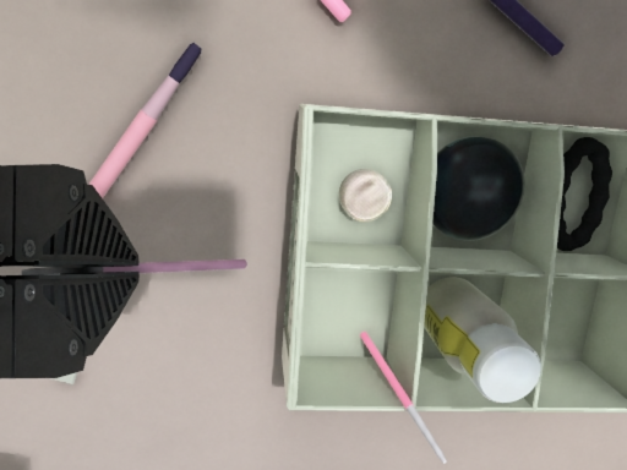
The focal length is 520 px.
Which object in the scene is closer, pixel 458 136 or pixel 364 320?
pixel 458 136

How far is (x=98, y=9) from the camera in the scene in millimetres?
287

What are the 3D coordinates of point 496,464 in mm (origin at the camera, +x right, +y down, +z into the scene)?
(142, 178, 400)

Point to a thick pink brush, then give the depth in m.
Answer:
(127, 142), 0.297 m

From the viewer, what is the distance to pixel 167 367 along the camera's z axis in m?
0.349

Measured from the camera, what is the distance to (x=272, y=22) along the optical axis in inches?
11.75

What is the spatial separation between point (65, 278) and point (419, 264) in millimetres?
202

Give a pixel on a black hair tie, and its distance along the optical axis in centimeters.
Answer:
[584,145], 32.3 centimeters

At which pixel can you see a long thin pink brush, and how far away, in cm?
[370,348], 33.9 cm

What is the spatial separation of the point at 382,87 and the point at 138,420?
0.904 ft

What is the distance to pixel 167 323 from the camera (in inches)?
13.42

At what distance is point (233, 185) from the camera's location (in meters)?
0.321

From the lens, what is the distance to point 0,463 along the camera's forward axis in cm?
35.5

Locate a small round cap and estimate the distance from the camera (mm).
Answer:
(374,195), 317 mm

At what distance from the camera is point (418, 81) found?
31.6cm

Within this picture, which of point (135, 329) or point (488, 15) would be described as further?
point (135, 329)

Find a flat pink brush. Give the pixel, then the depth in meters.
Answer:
[339, 12], 0.291 meters

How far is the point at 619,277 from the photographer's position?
31.2 centimetres

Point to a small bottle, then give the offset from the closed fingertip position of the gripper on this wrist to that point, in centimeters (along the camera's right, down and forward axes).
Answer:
(465, 333), offset (16.8, 4.3, 9.4)

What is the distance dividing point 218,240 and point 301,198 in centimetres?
7.7

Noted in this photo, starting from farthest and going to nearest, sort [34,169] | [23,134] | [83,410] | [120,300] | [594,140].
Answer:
[83,410], [594,140], [23,134], [120,300], [34,169]

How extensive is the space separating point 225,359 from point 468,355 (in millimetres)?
162

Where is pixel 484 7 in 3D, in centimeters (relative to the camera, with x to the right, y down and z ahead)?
(10.2, -13.6, 30.9)
